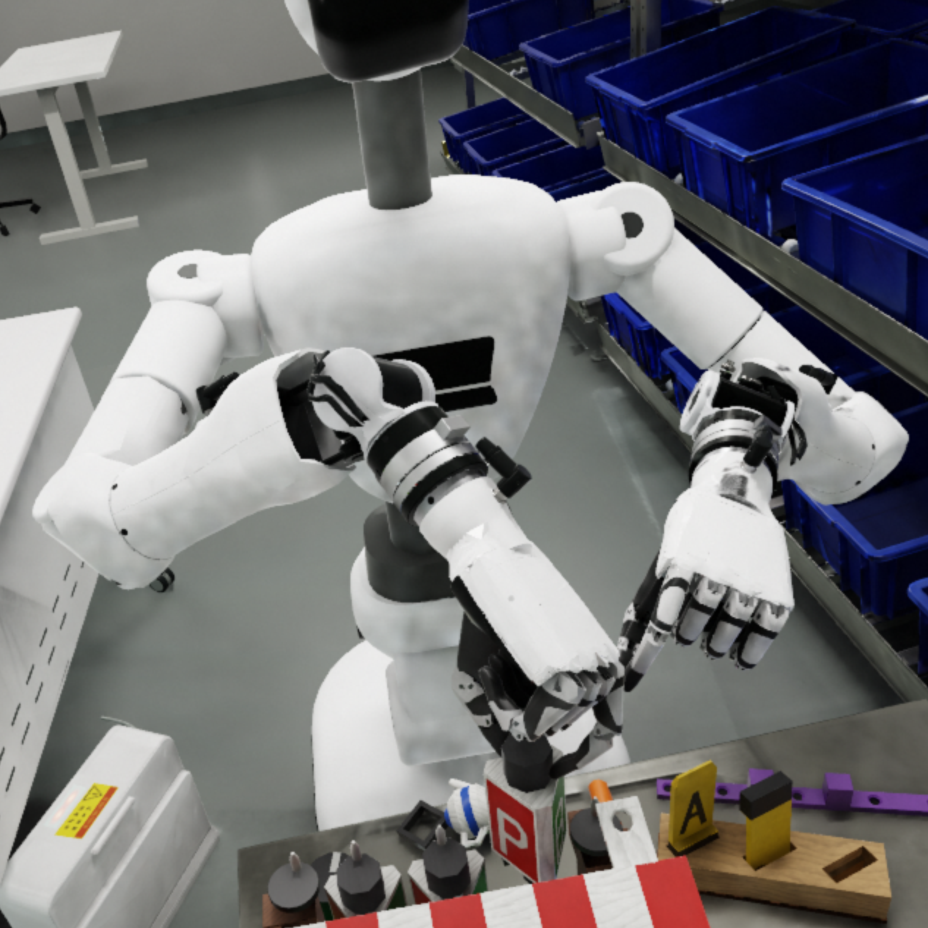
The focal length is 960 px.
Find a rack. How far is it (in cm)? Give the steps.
Position in the image: (861, 883)
Endpoints: (784, 907), (795, 831)
Size in the image = sqrt((795 - 784)^2 + (907 - 831)^2) = 77 px
Physical size: about 5.4 cm
Distance from the camera = focal length * physical size / size in the image = 960 * 5.4 / 77 = 67.3 cm
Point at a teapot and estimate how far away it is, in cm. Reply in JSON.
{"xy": [458, 815], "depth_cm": 75.5}
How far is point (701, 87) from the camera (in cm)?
206.5
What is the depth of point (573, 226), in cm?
91.3
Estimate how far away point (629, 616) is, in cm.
65.3
